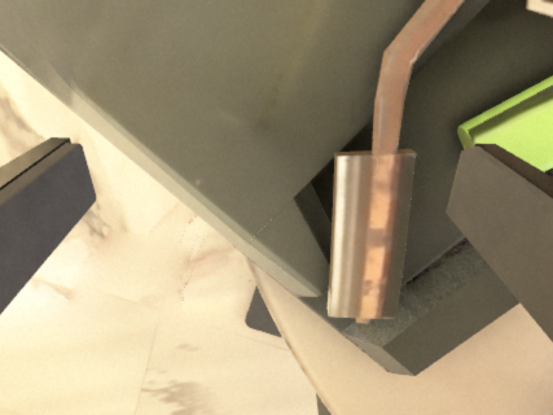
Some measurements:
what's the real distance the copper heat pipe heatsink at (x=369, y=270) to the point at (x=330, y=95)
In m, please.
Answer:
0.068 m
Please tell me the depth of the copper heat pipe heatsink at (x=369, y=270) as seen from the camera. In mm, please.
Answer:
136 mm
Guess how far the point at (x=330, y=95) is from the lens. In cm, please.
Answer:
12.1 cm
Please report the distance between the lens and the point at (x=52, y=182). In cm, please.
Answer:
6.1 cm
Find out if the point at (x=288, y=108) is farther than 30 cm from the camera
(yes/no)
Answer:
No
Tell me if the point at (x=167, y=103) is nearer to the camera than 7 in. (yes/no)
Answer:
Yes
